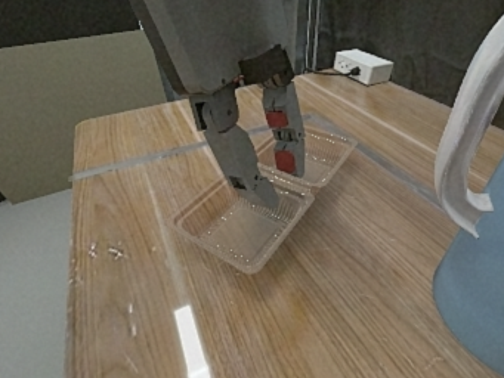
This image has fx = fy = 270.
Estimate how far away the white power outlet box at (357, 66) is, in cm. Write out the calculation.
Actual size ≈ 15.1 cm
Edge pixels: (335, 58), (389, 78)
Size in the image = √((389 − 335)² + (78 − 58)²) = 58 px
Depth = focal length × actual size ÷ size in the image = 270 × 15.1 ÷ 58 = 70.3 cm
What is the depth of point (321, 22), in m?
0.812
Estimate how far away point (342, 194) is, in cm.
39.3
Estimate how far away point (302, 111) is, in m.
0.587
